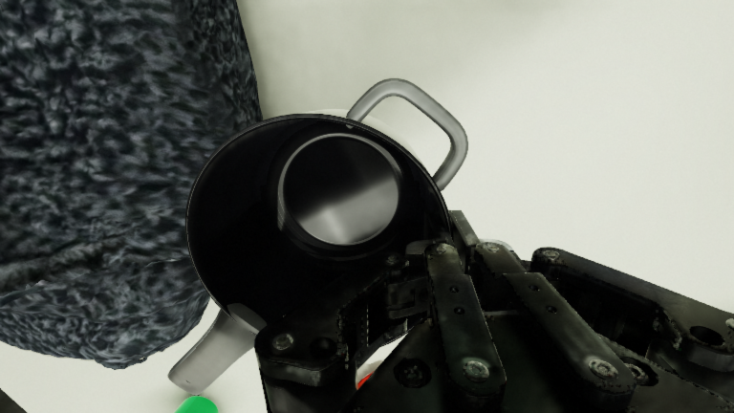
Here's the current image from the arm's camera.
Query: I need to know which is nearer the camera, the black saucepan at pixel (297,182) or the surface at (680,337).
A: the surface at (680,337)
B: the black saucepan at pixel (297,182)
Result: A
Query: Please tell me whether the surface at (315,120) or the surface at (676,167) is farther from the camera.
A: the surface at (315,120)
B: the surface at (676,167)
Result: B
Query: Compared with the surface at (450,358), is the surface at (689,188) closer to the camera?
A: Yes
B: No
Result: B
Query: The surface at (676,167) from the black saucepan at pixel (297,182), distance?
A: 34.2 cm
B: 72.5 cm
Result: A
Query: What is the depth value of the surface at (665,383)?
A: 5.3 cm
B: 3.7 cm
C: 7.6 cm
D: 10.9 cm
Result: C
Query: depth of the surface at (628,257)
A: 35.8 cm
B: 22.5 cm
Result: A
